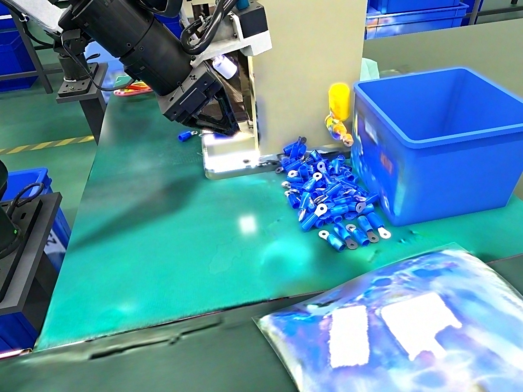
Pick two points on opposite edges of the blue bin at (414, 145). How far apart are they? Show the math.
True span: about 22.3 cm
Edges: (427, 71), (449, 217)
Span in pixels = sqrt((449 - 427)^2 + (217 - 71)^2) = 148 px
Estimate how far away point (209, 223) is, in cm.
54.4
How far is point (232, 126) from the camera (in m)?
0.46
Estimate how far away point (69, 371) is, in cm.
38.6
